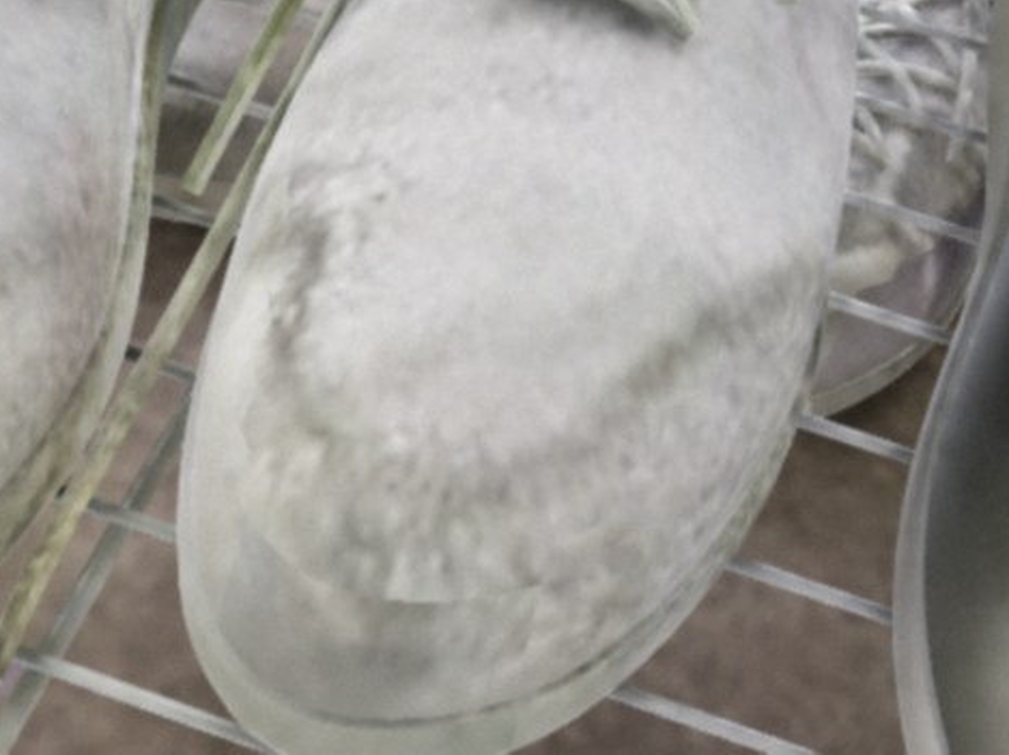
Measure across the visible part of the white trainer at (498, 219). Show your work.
Real size ≈ 9.6 cm
Edge pixels: (277, 101), (810, 387)
Size in the image = √((810 − 277)² + (387 − 101)²) = 605 px
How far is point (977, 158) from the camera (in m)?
0.512
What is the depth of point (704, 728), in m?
0.281
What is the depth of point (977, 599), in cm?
26.3
